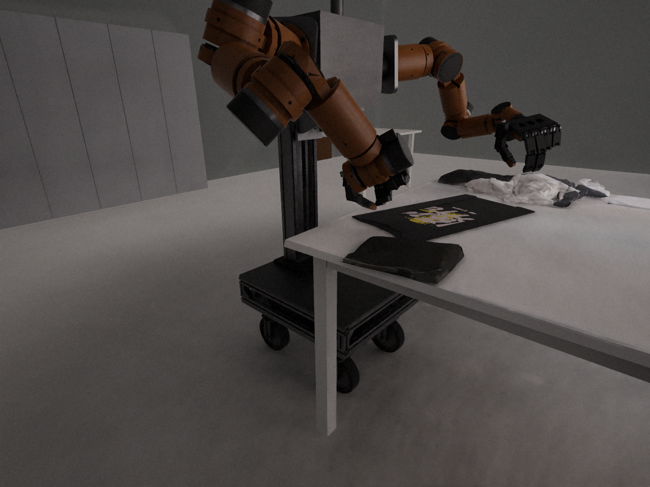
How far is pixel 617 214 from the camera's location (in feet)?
4.117

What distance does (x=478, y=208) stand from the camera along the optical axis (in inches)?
52.02

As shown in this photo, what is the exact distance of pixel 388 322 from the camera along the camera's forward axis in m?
1.461

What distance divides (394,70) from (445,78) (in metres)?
0.269

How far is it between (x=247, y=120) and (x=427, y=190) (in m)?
1.148

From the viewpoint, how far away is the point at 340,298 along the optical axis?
140.3 centimetres

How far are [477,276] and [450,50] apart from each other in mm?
1042

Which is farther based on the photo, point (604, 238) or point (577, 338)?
point (604, 238)

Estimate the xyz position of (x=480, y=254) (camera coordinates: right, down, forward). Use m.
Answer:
(0.399, 0.029, 0.939)

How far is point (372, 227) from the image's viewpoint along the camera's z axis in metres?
1.150

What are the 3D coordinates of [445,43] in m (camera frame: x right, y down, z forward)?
(0.484, -0.808, 1.472)

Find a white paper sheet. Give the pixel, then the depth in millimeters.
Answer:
[623,201], 1398 millimeters

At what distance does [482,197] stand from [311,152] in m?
0.729

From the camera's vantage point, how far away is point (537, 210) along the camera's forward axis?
130.8cm

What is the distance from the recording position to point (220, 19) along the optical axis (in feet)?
2.538

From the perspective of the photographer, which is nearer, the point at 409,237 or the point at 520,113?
the point at 409,237

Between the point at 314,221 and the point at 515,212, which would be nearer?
the point at 515,212

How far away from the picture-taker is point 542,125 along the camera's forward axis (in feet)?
4.046
